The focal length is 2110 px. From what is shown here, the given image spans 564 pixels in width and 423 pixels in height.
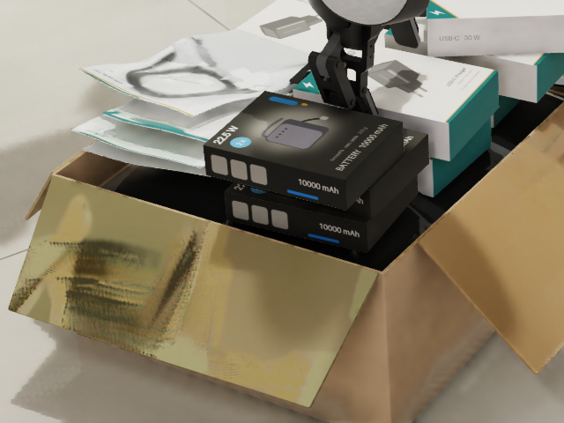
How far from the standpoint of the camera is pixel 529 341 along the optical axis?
170.2 cm

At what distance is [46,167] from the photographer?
2.175 m

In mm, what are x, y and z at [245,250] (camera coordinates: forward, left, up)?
(1722, 30, -32)

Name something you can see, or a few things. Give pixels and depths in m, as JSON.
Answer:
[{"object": "battery box", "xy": [277, 133], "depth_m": 1.695}, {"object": "black power bank box", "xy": [337, 230], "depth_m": 1.698}]

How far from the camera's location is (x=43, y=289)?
1791 mm

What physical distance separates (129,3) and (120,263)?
773mm

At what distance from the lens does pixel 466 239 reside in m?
1.727

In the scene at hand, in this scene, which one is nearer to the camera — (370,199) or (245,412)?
(370,199)

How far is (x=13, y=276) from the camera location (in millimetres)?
2008

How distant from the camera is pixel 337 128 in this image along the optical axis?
66.78 inches

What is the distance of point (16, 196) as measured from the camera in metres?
2.130

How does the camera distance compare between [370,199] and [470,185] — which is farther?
[470,185]

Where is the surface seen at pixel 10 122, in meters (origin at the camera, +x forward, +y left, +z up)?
(2.260, 0.291, 0.095)

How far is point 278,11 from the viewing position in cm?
201.9

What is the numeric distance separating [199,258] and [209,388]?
0.153m

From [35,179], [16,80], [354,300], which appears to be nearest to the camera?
[354,300]

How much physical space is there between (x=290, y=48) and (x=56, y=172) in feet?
0.825

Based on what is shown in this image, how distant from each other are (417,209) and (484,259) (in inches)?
3.27
